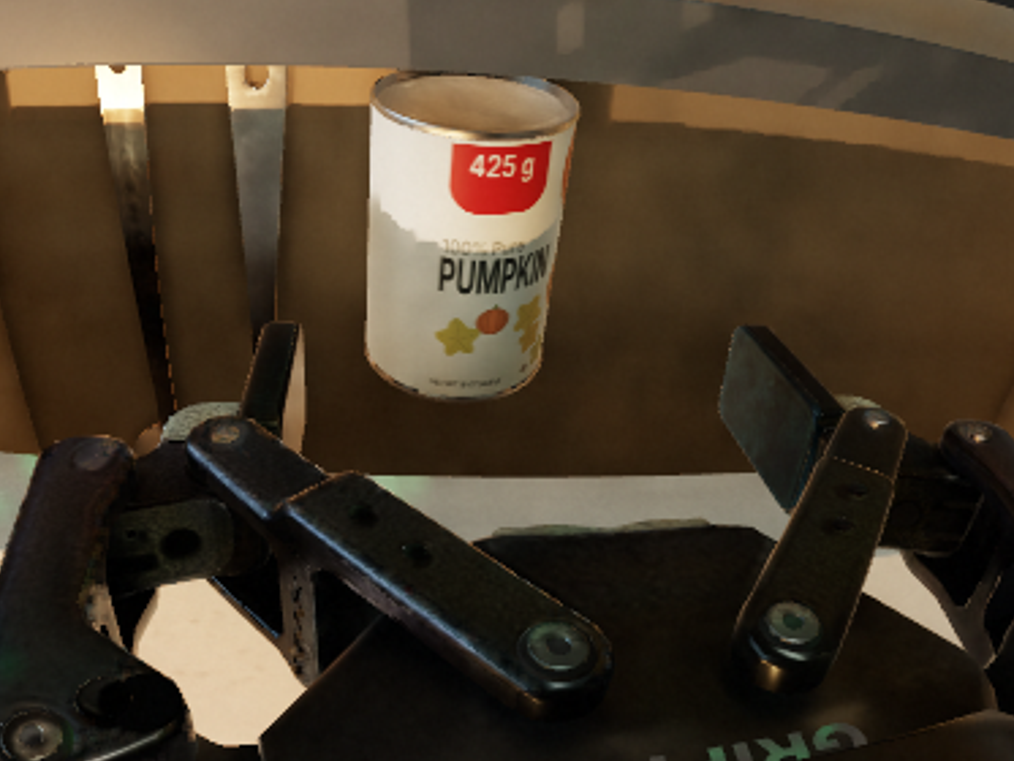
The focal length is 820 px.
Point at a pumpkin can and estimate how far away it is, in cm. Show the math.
Location: (487, 273)
Edges: (369, 234), (556, 239)
Apparent size = sqrt((556 - 369)**2 + (239 - 234)**2) = 187 px
Physical size ~ 6.8 cm
Distance from the camera = focal length * physical size / apparent size = 820 * 6.8 / 187 = 29.8 cm
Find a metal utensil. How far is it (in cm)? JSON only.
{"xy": [254, 180], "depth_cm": 33.6}
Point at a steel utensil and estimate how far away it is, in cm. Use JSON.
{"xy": [131, 153], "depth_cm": 33.1}
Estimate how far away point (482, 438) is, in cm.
42.6
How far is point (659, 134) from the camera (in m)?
0.335
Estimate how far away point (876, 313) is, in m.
0.389
